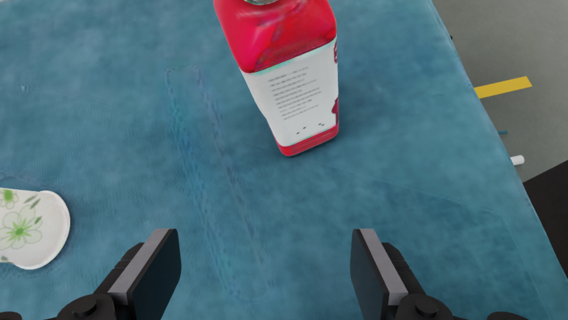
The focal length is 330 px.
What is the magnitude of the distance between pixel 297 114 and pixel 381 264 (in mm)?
156

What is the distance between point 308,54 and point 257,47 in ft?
0.10

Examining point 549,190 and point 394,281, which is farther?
point 549,190

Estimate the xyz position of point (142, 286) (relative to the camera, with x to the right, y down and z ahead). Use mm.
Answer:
(-40, 36, 92)

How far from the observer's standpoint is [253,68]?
7.03 inches

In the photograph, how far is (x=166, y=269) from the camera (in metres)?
0.11

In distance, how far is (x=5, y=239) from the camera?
26.5 cm

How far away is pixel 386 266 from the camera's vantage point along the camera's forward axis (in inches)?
3.80

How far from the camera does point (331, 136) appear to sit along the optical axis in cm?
29.7

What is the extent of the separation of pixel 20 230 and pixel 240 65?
247 mm

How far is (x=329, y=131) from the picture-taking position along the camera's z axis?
28.5cm

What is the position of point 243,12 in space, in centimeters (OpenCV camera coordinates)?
(-2.0, -7.3, 16.2)

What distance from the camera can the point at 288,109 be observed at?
228mm

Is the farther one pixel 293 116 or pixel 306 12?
pixel 293 116

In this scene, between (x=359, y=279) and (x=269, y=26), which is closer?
(x=359, y=279)

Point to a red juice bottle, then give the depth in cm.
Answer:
[281, 44], 16.9 cm

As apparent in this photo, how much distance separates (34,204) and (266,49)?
0.877 ft

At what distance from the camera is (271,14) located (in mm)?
160
